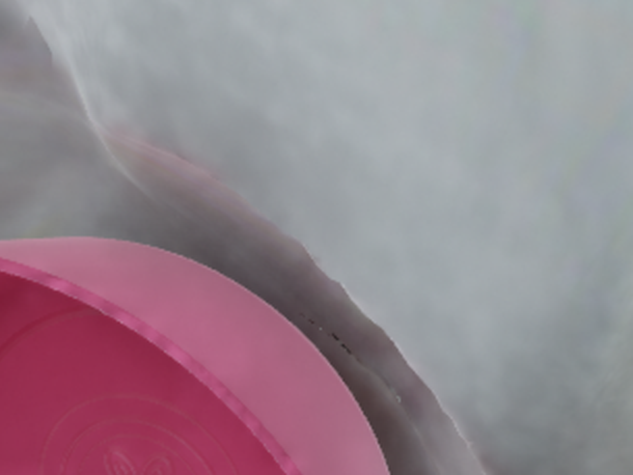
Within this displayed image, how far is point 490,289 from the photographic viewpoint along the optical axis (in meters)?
0.118

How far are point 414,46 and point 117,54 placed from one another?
0.171 feet

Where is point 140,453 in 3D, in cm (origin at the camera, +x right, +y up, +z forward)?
(-3.1, -3.8, 20.1)

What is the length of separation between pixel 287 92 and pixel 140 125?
0.030 m

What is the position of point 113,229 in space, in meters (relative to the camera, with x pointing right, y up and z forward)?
(-0.037, 0.001, 0.212)

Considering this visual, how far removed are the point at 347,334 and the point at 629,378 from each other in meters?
0.083

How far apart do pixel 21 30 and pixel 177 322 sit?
0.209 feet

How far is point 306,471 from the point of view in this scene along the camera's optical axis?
0.454ft

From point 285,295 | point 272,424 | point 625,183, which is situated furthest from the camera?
point 285,295

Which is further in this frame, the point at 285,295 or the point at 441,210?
the point at 285,295

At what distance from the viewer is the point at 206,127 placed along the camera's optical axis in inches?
5.69

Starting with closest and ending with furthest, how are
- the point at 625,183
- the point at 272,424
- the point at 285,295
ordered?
the point at 625,183 → the point at 272,424 → the point at 285,295

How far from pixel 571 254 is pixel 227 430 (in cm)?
9.7

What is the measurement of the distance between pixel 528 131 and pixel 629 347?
0.025m

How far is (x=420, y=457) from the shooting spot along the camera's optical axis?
0.656ft

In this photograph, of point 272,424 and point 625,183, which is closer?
point 625,183

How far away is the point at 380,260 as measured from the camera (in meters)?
0.128

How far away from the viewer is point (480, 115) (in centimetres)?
11.4

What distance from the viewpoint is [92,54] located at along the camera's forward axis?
0.162 m

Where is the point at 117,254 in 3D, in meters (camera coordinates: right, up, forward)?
(-0.029, -0.002, 0.167)

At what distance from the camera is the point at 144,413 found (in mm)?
198

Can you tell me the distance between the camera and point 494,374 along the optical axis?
0.123 meters
